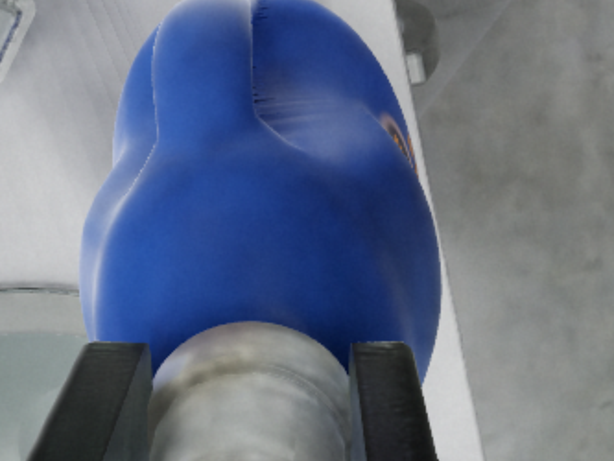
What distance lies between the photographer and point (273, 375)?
0.364 feet

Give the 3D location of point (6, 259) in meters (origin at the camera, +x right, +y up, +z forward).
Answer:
(-0.067, -0.006, 0.234)

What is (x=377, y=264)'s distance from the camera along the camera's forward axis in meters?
0.13

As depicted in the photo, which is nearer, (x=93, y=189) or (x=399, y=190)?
(x=399, y=190)

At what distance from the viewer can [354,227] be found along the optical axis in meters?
0.13

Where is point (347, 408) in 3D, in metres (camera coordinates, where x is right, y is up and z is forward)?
(0.004, -0.019, 0.113)

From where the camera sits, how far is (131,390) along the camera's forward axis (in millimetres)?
104

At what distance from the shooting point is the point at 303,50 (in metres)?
0.17

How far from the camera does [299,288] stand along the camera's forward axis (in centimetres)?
12.0

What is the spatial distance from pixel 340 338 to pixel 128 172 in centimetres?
4.9

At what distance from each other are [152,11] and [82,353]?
120mm

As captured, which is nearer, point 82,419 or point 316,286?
point 82,419

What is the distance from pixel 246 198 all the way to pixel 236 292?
0.036 feet

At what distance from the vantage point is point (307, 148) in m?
0.14

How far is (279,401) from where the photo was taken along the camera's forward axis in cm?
10.7

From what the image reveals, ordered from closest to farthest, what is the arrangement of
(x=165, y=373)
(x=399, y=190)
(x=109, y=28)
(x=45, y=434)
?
1. (x=45, y=434)
2. (x=165, y=373)
3. (x=399, y=190)
4. (x=109, y=28)

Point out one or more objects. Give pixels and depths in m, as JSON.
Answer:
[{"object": "blue detergent bottle", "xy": [270, 150], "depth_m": 0.126}]

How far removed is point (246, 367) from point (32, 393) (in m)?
0.22
